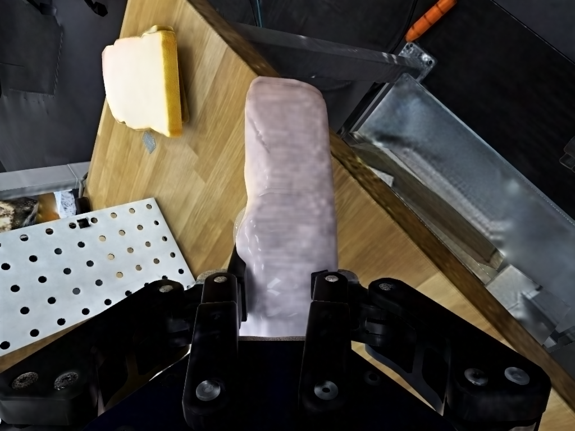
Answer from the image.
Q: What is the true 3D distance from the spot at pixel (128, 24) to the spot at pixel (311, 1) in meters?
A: 0.797 m.
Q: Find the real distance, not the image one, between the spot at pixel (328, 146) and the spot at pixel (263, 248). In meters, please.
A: 0.057 m.
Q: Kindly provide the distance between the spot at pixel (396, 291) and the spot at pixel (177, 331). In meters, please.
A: 0.077 m.
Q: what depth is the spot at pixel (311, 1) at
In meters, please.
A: 1.116 m.
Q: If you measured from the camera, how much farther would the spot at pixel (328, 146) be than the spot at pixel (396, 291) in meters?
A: 0.043 m.
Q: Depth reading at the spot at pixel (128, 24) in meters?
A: 0.480 m.
